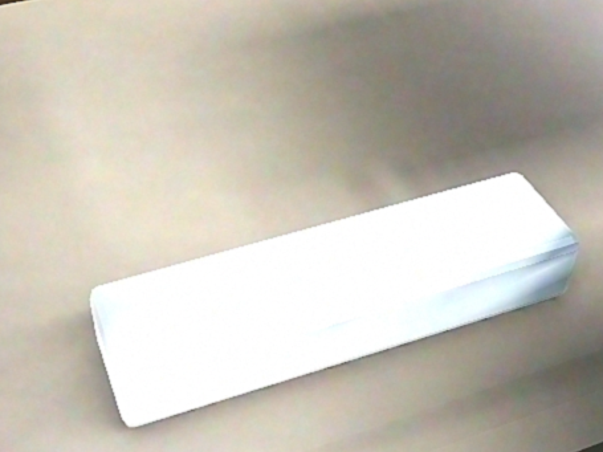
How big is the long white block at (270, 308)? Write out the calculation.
Actual size ≈ 23.9 cm
Opposite edges: (103, 360), (561, 219)
Size in the image = sqrt((561 - 103)^2 + (360 - 219)^2) = 479 px
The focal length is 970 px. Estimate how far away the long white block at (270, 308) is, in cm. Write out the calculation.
Distance from the camera = focal length * actual size / size in the image = 970 * 23.9 / 479 = 48.4 cm
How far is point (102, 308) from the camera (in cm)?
45.8
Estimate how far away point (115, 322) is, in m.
0.452
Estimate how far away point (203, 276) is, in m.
0.472
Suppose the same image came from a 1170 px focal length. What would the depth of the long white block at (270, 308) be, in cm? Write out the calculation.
Distance from the camera = focal length * actual size / size in the image = 1170 * 23.9 / 479 = 58.4 cm
